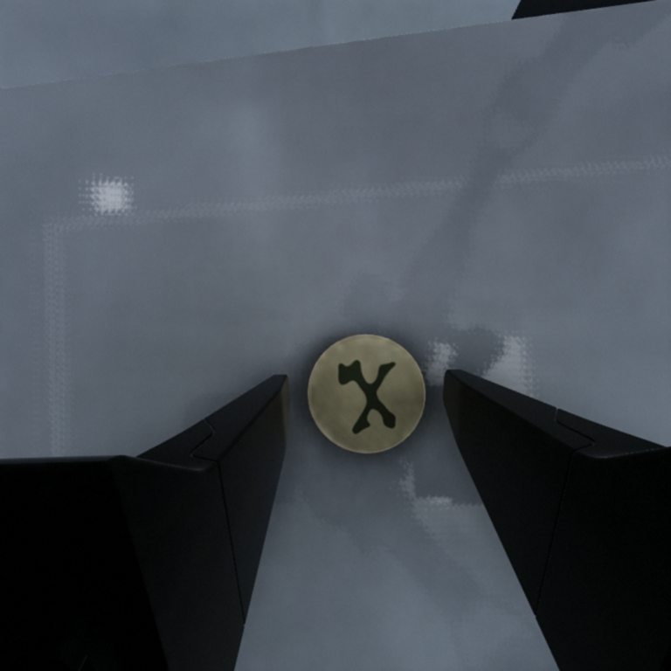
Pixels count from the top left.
Prompt: Is the spot at (498, 468) set back farther from the camera than the spot at (360, 408)?
Response: no

Prompt: For this image, determine the depth of the spot at (28, 610). Use cm.
Response: about 3.7 centimetres

Prompt: I need the actual distance from the spot at (234, 644) to the spot at (360, 408), not the on-screen one. Use cm.
Response: about 6.2 centimetres

Prompt: From the camera, how far is the spot at (512, 475)? Use cm.
Response: about 7.5 centimetres

